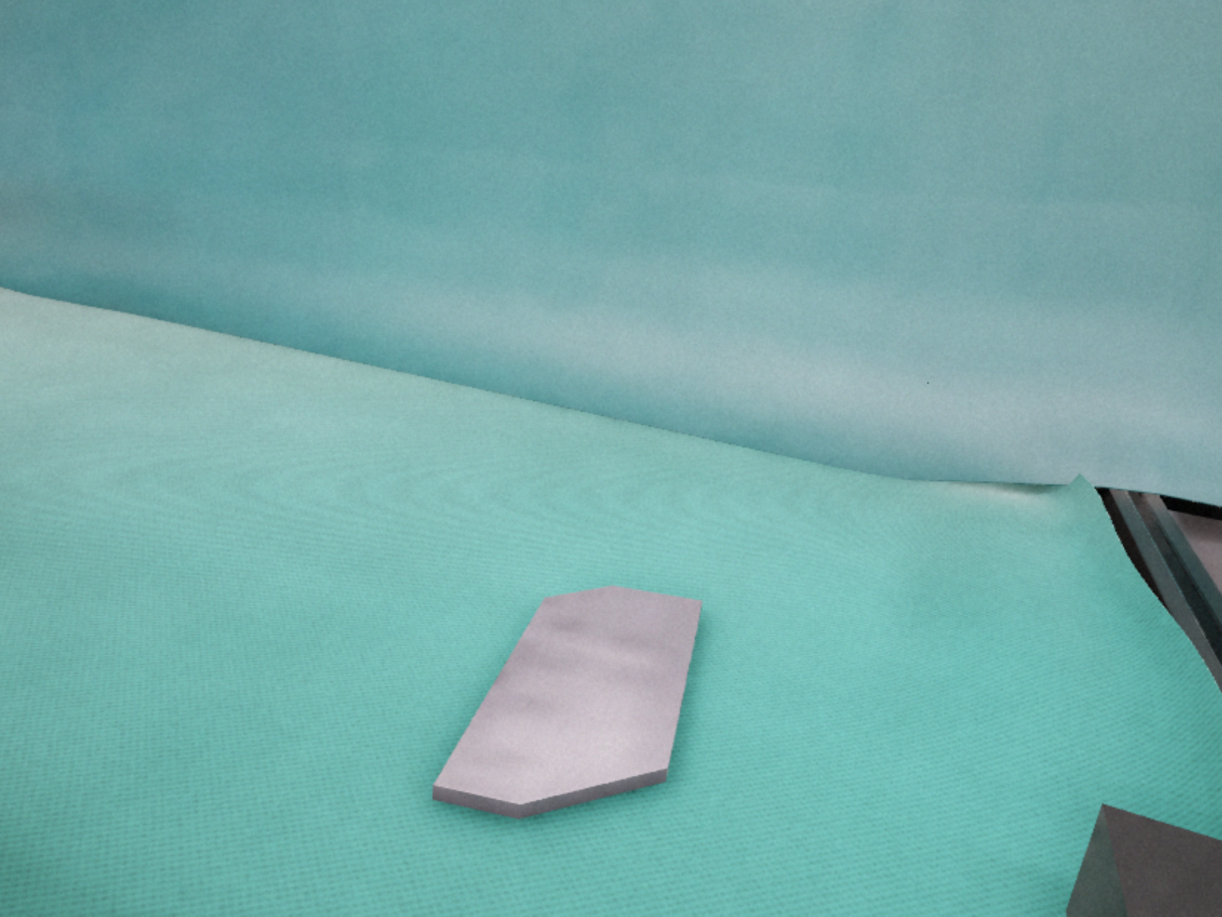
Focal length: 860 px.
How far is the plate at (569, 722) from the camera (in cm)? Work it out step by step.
Actual size ~ 4.5 cm
Edges: (493, 685), (678, 723)
Apparent size = sqrt((678 - 493)**2 + (723 - 685)**2) = 189 px
Depth = focal length * actual size / apparent size = 860 * 4.5 / 189 = 20.5 cm
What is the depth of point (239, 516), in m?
0.298
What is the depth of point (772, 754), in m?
0.201
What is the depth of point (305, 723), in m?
0.196
